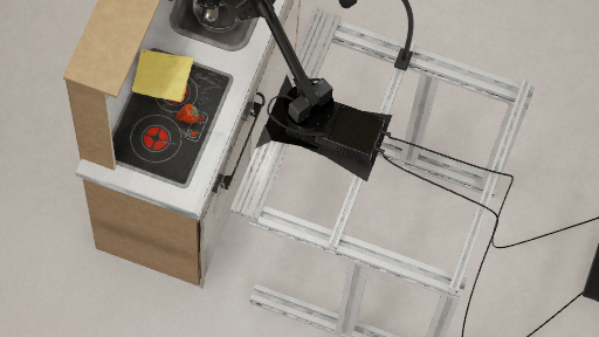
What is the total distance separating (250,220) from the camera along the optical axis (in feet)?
12.41

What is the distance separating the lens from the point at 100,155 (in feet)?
12.43

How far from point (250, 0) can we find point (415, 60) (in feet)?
1.62

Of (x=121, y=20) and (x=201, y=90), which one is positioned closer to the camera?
(x=121, y=20)

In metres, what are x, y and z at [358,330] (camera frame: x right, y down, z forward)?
(0.136, 0.373, 4.255)

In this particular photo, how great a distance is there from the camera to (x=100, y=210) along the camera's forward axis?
13.326 ft

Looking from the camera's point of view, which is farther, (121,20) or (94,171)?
(94,171)

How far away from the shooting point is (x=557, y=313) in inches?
169.73

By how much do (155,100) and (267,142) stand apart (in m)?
0.27

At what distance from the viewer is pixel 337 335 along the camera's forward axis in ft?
14.02

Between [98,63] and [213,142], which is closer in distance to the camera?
[98,63]

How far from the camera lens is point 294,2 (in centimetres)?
414.0

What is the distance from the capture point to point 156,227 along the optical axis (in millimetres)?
4032

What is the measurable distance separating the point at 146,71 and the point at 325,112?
0.42 m

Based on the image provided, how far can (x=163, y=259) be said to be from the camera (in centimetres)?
421.8

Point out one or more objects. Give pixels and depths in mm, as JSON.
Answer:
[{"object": "red strawberry", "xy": [191, 114], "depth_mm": 3848}, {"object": "yellow rag", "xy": [163, 68], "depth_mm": 3920}]

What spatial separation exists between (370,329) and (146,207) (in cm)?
64.5

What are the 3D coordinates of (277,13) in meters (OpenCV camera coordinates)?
(-0.047, -0.335, 3.989)
